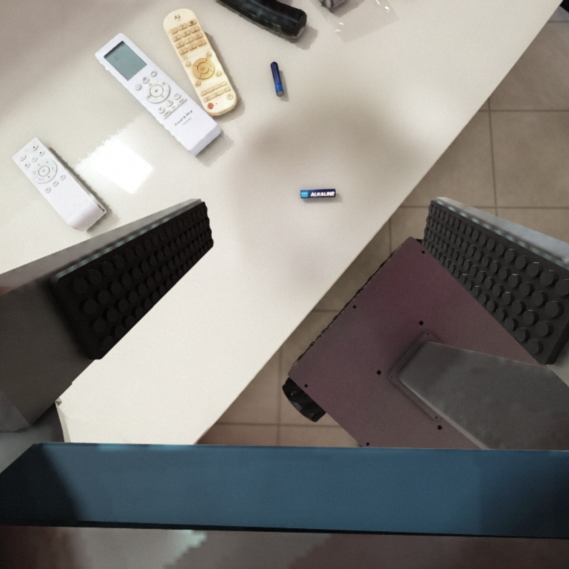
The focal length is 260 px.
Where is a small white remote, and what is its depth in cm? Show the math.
Location: (70, 190)
Edges: (45, 197), (71, 172)
Size in the image = √((71 − 45)² + (197 − 172)²) = 36 px
Physical size ≈ 4.2 cm
Depth = focal length × physical size / size in the image = 260 × 4.2 / 36 = 30.3 cm
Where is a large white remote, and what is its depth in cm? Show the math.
Location: (169, 96)
Edges: (144, 106), (171, 79)
Size in the image = √((171 − 144)² + (106 − 79)²) = 38 px
Physical size ≈ 4.8 cm
Depth = focal length × physical size / size in the image = 260 × 4.8 / 38 = 32.8 cm
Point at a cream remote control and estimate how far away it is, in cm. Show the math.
Location: (190, 52)
Edges: (174, 11), (225, 112)
Size in the image = √((225 − 174)² + (112 − 11)²) = 113 px
Physical size ≈ 14.9 cm
Depth = focal length × physical size / size in the image = 260 × 14.9 / 113 = 34.3 cm
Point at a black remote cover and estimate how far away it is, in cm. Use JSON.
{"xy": [283, 21], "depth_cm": 35.9}
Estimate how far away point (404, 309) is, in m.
0.772
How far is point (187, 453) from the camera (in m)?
0.020
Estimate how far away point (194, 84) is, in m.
0.338
